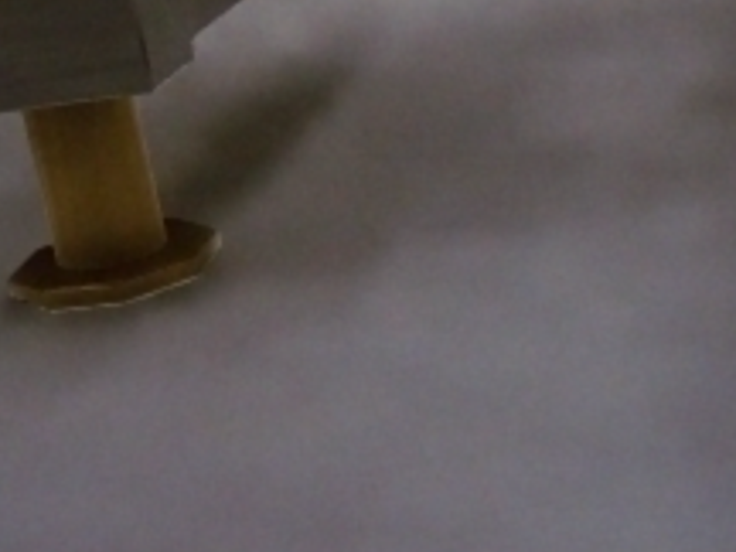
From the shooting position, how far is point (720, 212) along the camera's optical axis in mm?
189

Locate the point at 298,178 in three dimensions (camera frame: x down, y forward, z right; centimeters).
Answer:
(-1.0, 22.4, -0.7)

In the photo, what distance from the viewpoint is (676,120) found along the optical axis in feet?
0.72

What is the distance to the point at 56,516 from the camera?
5.96 inches

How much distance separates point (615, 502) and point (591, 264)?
47 mm

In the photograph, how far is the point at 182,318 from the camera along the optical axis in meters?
0.19

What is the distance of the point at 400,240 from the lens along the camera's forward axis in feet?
0.65

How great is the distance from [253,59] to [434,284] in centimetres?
10.5

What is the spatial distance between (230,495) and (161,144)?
0.10 metres

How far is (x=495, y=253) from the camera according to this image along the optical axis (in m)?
0.19

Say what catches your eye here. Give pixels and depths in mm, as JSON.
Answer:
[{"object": "yellow flanged shaft", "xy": [73, 274], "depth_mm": 196}]

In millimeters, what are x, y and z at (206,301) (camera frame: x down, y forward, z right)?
(2, 191, -14)

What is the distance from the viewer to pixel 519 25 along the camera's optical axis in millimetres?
273

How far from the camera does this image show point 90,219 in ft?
0.64
